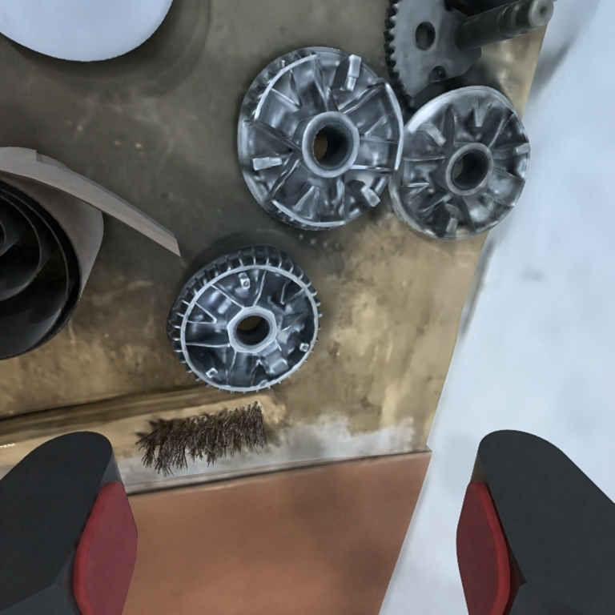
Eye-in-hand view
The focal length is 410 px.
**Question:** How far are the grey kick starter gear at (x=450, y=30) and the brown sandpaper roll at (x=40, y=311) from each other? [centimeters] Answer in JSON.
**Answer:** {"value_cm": 29.7}

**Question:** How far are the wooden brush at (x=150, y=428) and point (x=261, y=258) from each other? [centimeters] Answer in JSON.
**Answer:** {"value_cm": 14.2}

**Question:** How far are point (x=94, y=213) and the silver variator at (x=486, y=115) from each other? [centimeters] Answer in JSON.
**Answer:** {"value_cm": 26.3}

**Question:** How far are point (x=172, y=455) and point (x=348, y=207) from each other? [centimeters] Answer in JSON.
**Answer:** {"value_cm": 20.7}

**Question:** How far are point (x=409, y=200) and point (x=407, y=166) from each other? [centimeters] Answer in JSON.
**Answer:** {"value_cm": 2.4}

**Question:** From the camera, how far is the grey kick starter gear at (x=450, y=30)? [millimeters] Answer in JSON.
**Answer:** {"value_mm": 267}

